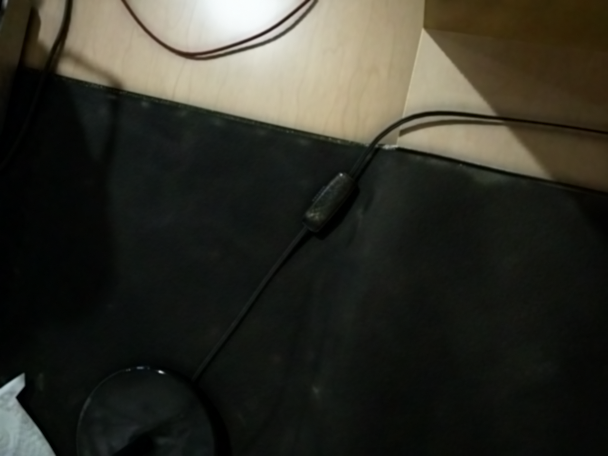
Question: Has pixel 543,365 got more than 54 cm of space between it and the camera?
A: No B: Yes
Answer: A

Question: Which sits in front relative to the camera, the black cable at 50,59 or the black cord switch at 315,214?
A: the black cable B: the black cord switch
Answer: B

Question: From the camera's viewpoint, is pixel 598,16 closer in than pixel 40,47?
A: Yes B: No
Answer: A

